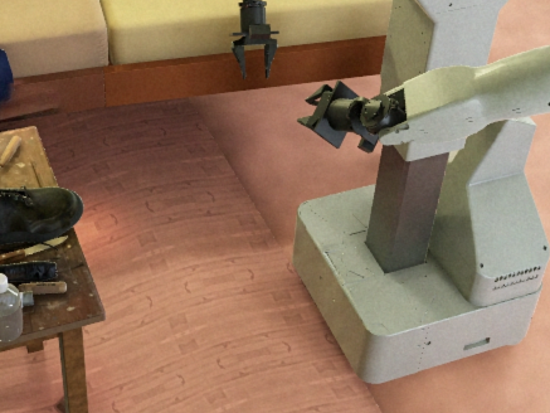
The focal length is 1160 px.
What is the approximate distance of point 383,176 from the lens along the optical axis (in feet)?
9.260

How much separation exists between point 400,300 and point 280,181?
0.770 meters

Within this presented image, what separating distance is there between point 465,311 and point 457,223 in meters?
0.218

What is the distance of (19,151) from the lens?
8.216ft

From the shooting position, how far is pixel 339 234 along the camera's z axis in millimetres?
3033

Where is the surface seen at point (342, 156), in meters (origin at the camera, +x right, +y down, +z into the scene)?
(0.212, -0.155, 3.626)

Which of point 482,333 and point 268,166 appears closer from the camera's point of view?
point 482,333

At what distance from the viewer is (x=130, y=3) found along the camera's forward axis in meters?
3.155

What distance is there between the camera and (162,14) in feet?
10.257

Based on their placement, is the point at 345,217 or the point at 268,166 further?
the point at 268,166

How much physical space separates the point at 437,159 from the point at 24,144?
950 millimetres

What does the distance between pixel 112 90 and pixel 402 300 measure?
3.213 ft

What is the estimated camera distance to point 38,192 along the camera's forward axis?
233.2cm

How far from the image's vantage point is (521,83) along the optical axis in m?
1.838

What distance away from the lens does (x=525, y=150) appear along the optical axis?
285.9 centimetres

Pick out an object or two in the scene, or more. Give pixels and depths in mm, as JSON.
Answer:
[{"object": "black shoe", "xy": [4, 214], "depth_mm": 2261}, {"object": "clear bottle", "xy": [1, 314], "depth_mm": 2060}, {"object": "black cylinder", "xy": [15, 273], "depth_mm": 2206}]

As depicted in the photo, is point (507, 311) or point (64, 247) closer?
point (64, 247)

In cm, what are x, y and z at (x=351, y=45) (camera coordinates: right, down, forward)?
(21.7, -45.3, 328.0)
